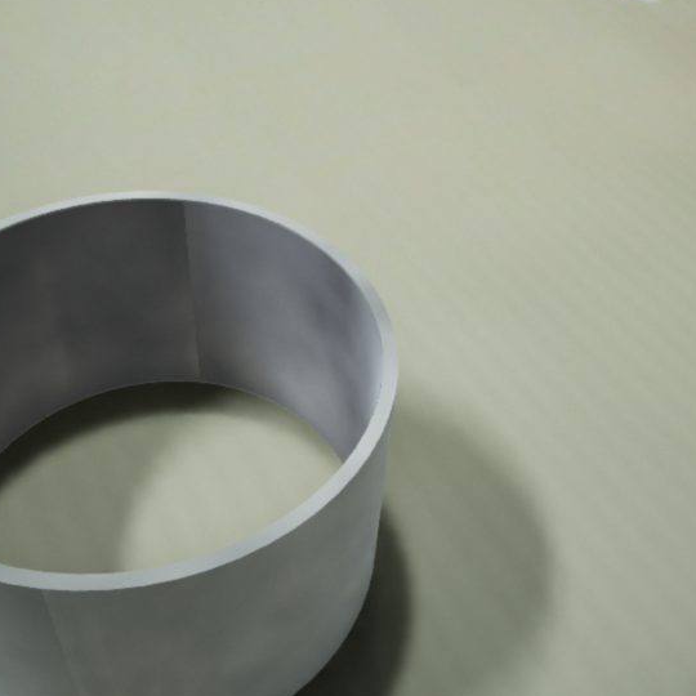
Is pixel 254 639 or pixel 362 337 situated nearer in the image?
pixel 254 639

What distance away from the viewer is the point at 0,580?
0.351 ft

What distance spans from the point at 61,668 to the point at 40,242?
0.245 feet

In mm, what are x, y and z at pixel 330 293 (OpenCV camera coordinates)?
(-3, -10, 158)

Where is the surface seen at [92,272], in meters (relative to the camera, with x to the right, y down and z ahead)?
(-0.048, -0.014, 0.170)

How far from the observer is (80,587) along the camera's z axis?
0.11 metres

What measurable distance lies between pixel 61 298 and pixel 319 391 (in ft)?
0.17

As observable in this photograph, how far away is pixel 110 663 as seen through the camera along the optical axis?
12.0cm

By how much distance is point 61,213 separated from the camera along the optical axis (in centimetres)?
15.9

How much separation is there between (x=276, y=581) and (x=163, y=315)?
0.08 meters

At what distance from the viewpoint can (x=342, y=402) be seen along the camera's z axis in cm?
17.1

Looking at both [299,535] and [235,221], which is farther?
[235,221]

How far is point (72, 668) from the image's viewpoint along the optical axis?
0.397ft

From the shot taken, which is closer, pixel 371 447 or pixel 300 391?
pixel 371 447

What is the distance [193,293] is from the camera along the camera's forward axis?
6.99 inches

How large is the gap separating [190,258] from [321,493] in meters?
0.07

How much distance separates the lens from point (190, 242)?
0.554 feet
